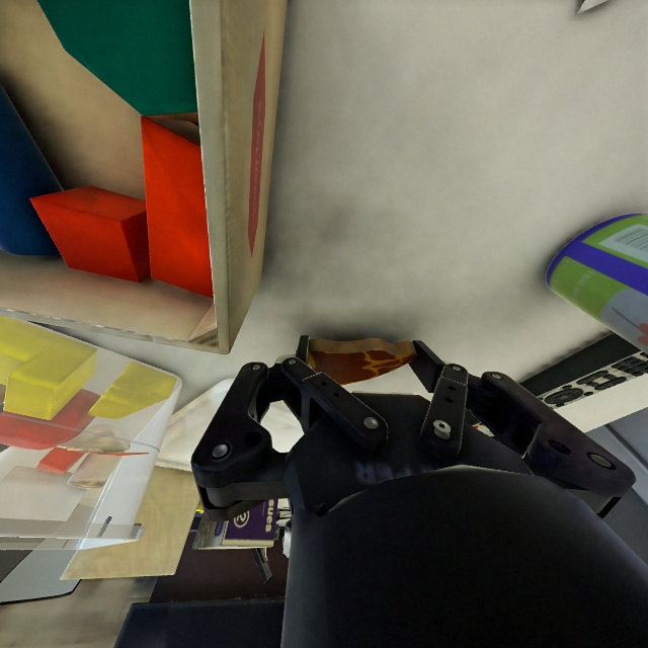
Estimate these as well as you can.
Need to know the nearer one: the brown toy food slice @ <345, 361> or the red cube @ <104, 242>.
red cube
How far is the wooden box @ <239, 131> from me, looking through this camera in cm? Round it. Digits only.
5
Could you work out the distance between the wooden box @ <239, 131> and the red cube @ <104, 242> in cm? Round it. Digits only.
8
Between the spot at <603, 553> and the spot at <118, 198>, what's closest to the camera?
spot at <603, 553>
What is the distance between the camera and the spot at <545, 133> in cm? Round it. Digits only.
9
